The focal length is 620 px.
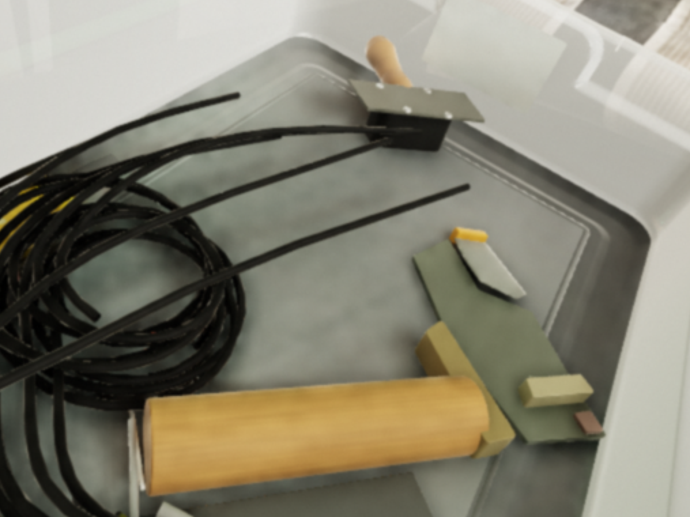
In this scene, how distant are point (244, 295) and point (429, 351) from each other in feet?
0.34

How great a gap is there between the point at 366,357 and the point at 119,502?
0.14 m

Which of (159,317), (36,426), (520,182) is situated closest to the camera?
(36,426)

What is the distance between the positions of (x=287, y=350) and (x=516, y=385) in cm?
12.8

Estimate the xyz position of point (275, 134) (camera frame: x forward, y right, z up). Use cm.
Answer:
(38.7, -4.4, 7.9)

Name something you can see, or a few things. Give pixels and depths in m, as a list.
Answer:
- light wooden cylinder (331, 431): 0.275 m

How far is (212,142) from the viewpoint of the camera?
357 mm

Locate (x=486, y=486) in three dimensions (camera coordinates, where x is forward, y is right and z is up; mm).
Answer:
(310, 67, -108)

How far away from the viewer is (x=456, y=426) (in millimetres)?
300

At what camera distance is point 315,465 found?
0.28 metres

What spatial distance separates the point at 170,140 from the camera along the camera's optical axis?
0.42m

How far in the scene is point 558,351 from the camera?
0.39m

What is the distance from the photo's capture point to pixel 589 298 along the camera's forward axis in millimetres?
433

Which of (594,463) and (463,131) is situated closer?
(594,463)

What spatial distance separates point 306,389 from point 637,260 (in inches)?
12.13

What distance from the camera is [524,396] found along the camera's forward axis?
0.34 metres

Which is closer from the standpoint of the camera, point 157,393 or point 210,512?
point 210,512

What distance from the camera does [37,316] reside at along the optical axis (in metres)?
0.28
